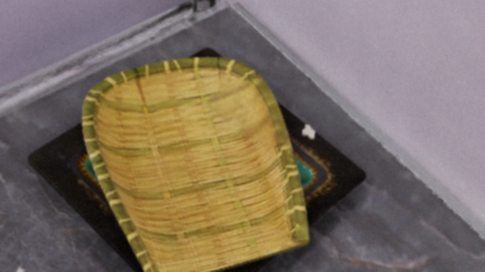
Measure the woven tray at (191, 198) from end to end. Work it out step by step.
True size ≈ 16.2 cm
Edge pixels: (102, 190), (289, 137)
Apparent size = √((289 - 102)² + (190 - 137)²) = 194 px
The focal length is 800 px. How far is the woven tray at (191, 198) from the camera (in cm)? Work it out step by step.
Distance = focal length × true size / apparent size = 800 × 16.2 / 194 = 66.8 cm
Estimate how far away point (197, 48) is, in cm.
80.4
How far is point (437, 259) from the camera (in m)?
0.683
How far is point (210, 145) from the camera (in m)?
0.703
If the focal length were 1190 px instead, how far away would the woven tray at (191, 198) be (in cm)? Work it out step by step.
Distance = focal length × true size / apparent size = 1190 × 16.2 / 194 = 99.4 cm
